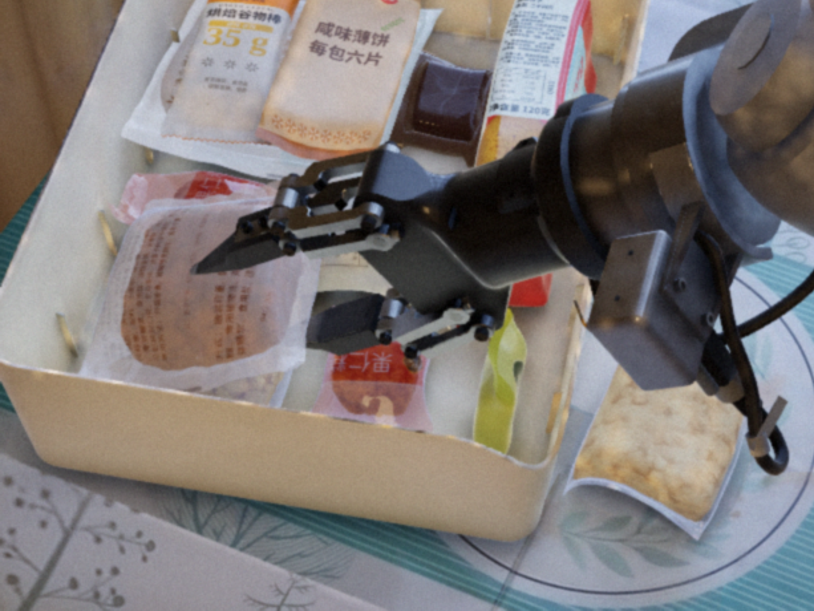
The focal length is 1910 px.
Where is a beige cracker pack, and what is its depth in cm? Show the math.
Position in the image: (323, 64)
Opposite edges: (286, 49), (398, 87)
Size in pixels = sqrt((398 - 286)^2 + (87 - 49)^2) = 118 px
Physical size: about 6.0 cm
Distance = focal length * physical size / size in pixels = 1910 * 6.0 / 118 = 97.1 cm
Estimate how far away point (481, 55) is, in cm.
101.9
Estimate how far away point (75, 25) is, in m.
1.08
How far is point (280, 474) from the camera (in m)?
0.83
